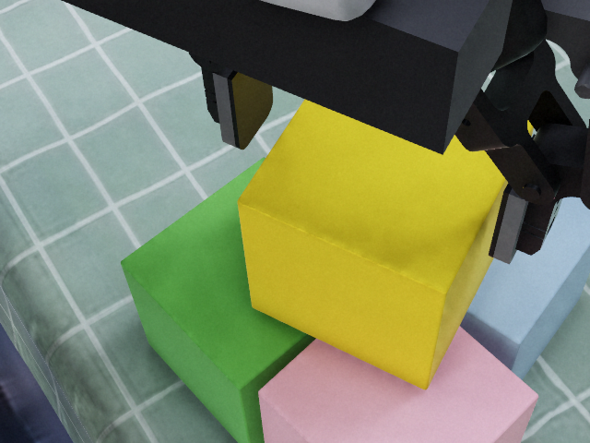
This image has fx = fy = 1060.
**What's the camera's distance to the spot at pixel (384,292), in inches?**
Maybe 12.8 in.

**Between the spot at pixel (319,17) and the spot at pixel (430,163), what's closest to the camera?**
That's the spot at pixel (319,17).

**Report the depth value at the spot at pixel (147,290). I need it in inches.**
It's roughly 15.4 in from the lens.

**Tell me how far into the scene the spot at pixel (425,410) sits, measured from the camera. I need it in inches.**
Roughly 14.3 in.

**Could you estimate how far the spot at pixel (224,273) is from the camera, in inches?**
15.5 in.

